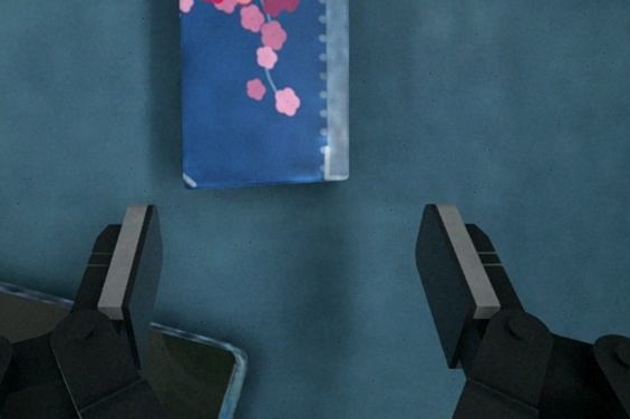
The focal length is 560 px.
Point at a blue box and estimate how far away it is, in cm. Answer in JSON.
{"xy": [291, 124], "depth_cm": 16.4}
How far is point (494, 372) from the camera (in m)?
0.10
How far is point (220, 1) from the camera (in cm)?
16.1
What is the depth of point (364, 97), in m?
0.20
